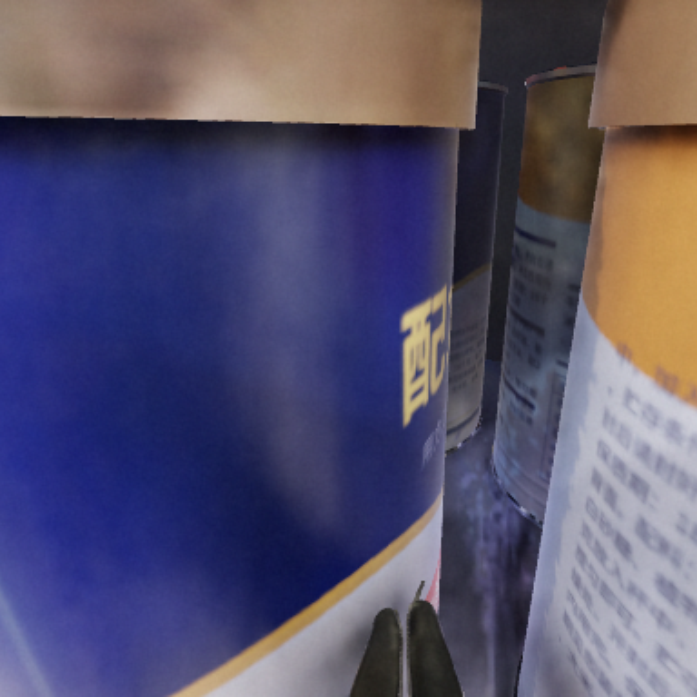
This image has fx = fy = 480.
<question>Compare the point at (601, 414) and the point at (471, 215): which is nearer the fingertips?</question>
<answer>The point at (601, 414).</answer>
<question>Quick one: lateral offset from the jaws to the point at (471, 679)?</question>
<answer>0.8 inches right.</answer>
<question>How far in front of the tool tip does the point at (471, 679) sit along the gripper's pointing direction, ignoring sideways offset?</question>
<answer>1.7 inches.</answer>
